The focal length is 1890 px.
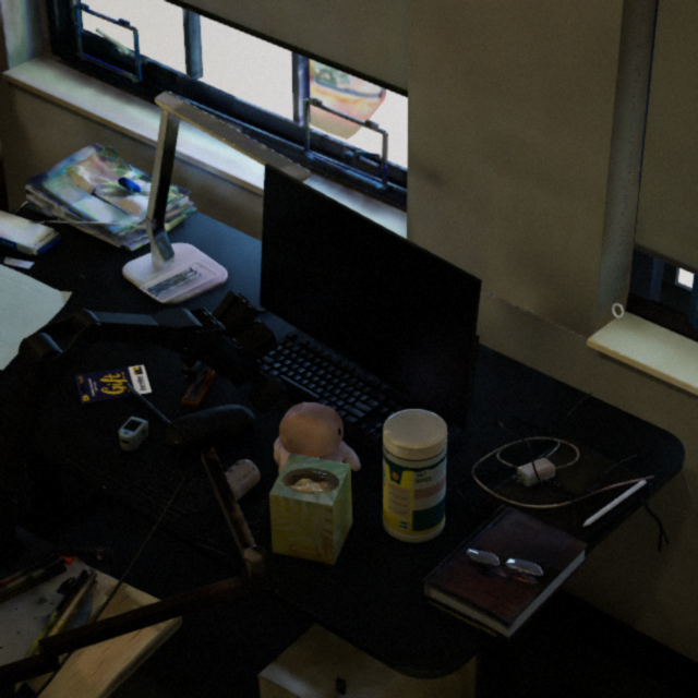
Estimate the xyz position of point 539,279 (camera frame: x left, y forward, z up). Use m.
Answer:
(-0.372, 3.704, 0.136)

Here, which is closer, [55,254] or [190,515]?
[190,515]

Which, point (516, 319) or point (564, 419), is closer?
point (564, 419)

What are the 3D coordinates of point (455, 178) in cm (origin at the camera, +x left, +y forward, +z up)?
(-21.0, 373.5, 33.7)

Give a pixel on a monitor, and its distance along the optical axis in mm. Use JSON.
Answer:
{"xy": [406, 320], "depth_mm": 3375}

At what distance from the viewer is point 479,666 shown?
3497 millimetres

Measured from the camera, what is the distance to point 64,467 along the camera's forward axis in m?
3.43

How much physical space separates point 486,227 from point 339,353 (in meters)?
0.42

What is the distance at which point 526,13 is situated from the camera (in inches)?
134.85

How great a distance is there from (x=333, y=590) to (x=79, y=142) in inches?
69.25

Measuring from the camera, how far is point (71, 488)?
4.45 meters

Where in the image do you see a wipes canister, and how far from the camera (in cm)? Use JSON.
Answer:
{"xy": [417, 521], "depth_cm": 322.5}

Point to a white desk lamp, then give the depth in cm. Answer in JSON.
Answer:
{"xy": [158, 262], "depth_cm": 393.5}

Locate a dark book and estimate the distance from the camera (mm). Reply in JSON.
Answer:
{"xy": [529, 536], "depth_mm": 3191}

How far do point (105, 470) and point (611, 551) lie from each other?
1.12m

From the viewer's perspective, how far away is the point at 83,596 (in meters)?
3.07

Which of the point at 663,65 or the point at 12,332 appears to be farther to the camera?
the point at 12,332

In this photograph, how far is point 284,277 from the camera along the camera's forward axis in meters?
3.59

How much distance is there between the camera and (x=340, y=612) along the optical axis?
3117 millimetres

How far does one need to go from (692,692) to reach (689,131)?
1238 millimetres

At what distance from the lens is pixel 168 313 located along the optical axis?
10.212 feet

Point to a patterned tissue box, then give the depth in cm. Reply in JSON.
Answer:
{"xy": [322, 489], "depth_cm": 318.5}
